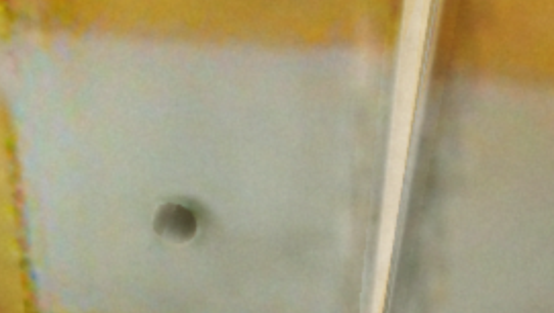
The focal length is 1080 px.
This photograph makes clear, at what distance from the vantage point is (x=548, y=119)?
0.254 metres

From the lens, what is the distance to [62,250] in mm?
316

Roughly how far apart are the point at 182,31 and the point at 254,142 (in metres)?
0.035

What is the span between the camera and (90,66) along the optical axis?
0.283 metres

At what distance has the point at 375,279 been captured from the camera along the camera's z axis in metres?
0.308

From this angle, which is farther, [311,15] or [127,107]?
[127,107]

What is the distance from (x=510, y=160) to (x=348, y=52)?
4.7cm

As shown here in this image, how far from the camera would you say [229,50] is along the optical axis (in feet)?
0.892

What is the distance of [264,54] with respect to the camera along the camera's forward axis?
270mm

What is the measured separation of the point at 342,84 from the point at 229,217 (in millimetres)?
53

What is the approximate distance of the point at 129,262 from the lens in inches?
12.30

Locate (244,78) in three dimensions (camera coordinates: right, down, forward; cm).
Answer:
(-0.8, -2.0, 27.5)

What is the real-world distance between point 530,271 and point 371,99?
0.194 feet

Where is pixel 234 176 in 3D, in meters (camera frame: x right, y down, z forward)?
(-0.012, 0.006, 0.290)

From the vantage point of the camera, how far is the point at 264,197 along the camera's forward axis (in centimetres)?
29.1

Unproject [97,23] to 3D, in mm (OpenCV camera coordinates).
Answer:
(-46, -34, 277)

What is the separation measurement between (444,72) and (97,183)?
10.4 centimetres

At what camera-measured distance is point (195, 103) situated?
0.282m

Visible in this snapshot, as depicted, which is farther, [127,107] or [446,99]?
[127,107]
